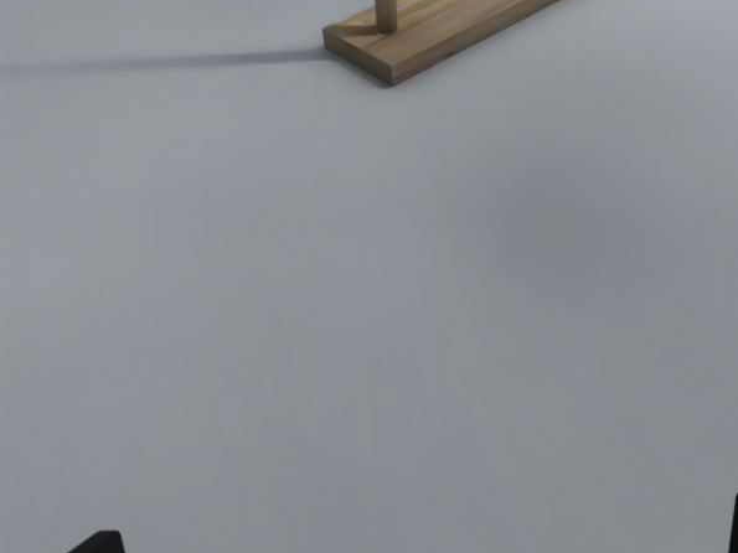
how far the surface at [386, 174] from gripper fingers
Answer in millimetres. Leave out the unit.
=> 348
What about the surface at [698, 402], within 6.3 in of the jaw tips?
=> No
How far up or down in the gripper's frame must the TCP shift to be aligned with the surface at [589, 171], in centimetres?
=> 5 down
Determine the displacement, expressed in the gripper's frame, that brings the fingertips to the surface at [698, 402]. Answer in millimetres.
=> 121 right; 107 down; 188 forward
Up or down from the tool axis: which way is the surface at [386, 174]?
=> down
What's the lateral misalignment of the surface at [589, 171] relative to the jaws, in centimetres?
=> 10 right
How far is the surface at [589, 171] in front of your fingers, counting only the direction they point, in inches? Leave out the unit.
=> 13
